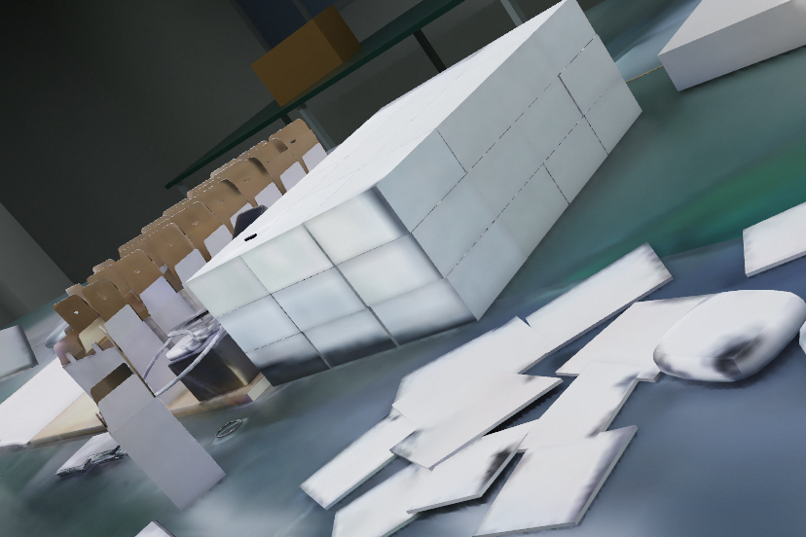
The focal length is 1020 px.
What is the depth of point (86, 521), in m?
1.177
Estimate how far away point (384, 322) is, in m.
0.983
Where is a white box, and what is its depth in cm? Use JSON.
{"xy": [302, 256], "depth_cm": 97.3}
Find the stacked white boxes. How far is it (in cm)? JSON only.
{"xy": [545, 116], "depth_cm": 103.8}
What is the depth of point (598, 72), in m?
1.114
